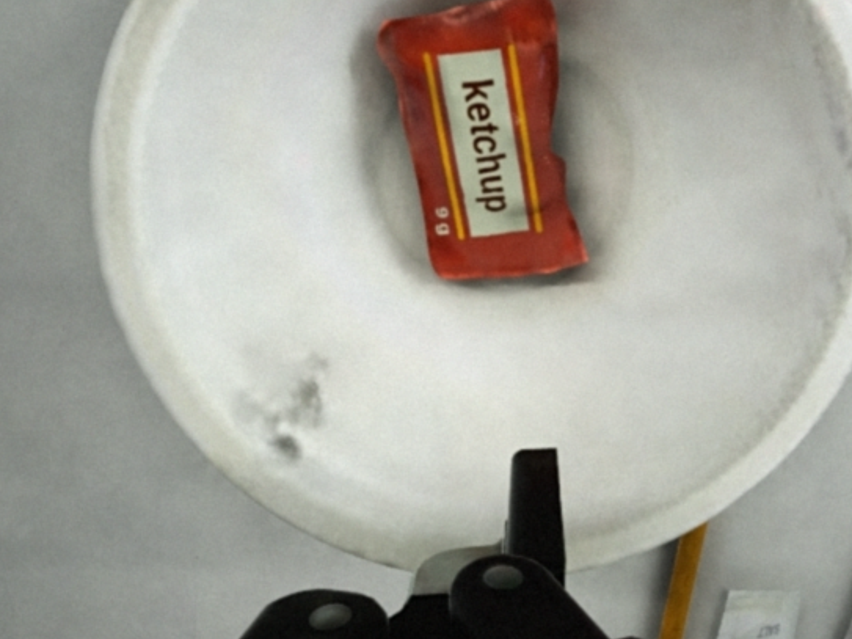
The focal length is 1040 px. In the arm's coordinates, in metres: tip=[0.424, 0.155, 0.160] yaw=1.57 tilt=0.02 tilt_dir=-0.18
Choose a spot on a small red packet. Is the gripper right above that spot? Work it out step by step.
Small red packet: pixel (521, 225)
Going straight down, the gripper lands at: (659, 335)
Offset right in the picture: about -0.032 m
Offset up in the picture: about 0.025 m
Picture right, in the arm's axes = (cos(yaw), sin(yaw)) = (cos(1.57), sin(1.57)) = (0.001, 1.000)
Picture up, in the arm's axes = (-sin(yaw), cos(yaw)) = (-1.000, 0.001)
Move = offset right * picture right + offset up * picture up = -0.032 * (0.001, 1.000) + 0.025 * (-1.000, 0.001) = (-0.025, -0.032) m
Target = tip + move = (0.424, 0.155) + (-0.025, -0.032) = (0.399, 0.123) m
Distance to move = sqrt((-0.025)^2 + (-0.032)^2) = 0.041 m
Lined up (within 0.02 m)? 0.041 >= 0.02, so no
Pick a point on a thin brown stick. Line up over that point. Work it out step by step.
Thin brown stick: pixel (686, 581)
Going straight down, the gripper lands at: (659, 335)
Offset right in the picture: about 0.010 m
Offset up in the picture: about -0.078 m
Picture right, in the arm's axes = (cos(yaw), sin(yaw)) = (cos(1.57), sin(1.57)) = (0.001, 1.000)
Picture up, in the arm's axes = (-sin(yaw), cos(yaw)) = (-1.000, 0.001)
Move = offset right * picture right + offset up * picture up = 0.010 * (0.001, 1.000) + (-0.078) * (-1.000, 0.001) = (0.078, 0.010) m
Target = tip + move = (0.424, 0.155) + (0.078, 0.010) = (0.502, 0.165) m
Distance to move = sqrt(0.078^2 + 0.010^2) = 0.079 m
Lined up before moving (within 0.02 m)? 0.079 >= 0.02, so no
